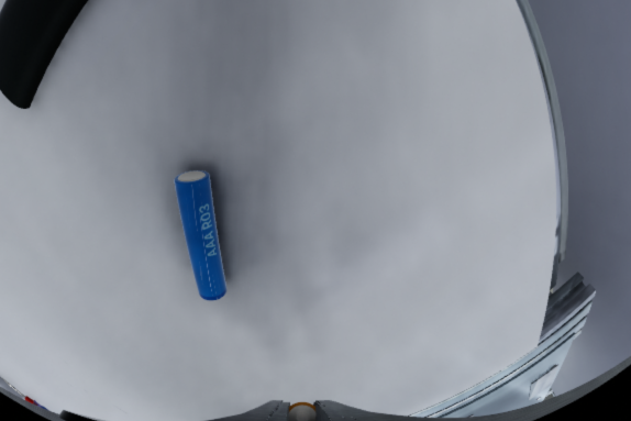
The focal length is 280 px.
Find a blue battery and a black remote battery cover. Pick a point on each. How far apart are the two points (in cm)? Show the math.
Blue battery: pixel (194, 195), depth ≈ 7.2 cm
Black remote battery cover: pixel (28, 34), depth ≈ 4.9 cm
Offset across the image ≈ 7.7 cm
Depth offset = 7.2 − 4.9 = 2.3 cm
Total distance = √(offset across the image² + depth offset²) = √(7.7² + 2.3²) = 8.0 cm
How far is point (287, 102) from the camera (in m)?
0.072
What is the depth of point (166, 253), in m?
0.093
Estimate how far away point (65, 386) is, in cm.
16.7
